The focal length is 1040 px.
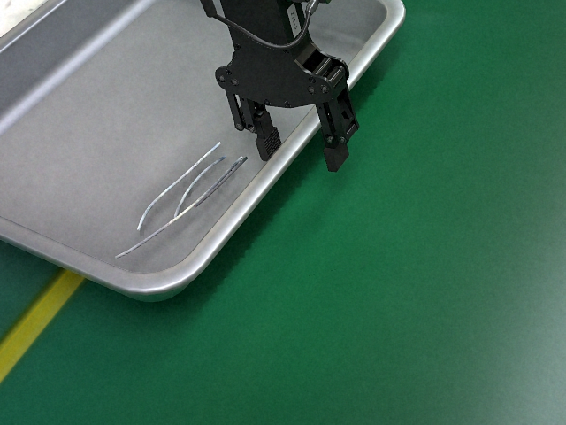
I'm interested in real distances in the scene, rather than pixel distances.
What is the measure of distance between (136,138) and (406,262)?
230 millimetres

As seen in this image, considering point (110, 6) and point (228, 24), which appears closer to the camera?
point (228, 24)

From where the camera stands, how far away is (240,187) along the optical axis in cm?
74.0

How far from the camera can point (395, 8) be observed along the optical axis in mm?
812

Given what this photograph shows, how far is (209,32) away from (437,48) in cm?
19.1

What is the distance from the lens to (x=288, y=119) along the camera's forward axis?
0.791 meters

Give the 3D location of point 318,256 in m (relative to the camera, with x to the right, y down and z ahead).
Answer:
(0.024, 0.029, 0.692)

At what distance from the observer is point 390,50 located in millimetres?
853

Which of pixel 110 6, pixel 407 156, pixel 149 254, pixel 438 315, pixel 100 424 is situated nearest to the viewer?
pixel 100 424

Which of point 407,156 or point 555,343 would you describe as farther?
point 407,156

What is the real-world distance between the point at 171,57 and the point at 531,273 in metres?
0.350

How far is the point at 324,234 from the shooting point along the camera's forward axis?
70.7 centimetres

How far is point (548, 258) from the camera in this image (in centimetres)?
68.5

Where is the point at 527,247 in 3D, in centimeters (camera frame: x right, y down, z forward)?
(16.2, 2.3, 69.3)

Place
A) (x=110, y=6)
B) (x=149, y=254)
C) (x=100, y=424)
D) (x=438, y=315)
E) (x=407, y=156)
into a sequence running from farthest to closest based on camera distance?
(x=110, y=6)
(x=407, y=156)
(x=149, y=254)
(x=438, y=315)
(x=100, y=424)

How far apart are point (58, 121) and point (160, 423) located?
0.951 feet

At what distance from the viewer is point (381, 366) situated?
627mm

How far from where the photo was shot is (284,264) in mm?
688

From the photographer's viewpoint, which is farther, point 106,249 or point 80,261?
point 106,249

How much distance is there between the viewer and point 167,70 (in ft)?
2.755

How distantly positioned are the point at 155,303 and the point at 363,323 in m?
0.133

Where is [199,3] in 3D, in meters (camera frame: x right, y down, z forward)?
(-0.073, -0.181, 0.906)

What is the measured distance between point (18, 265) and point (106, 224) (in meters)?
0.065
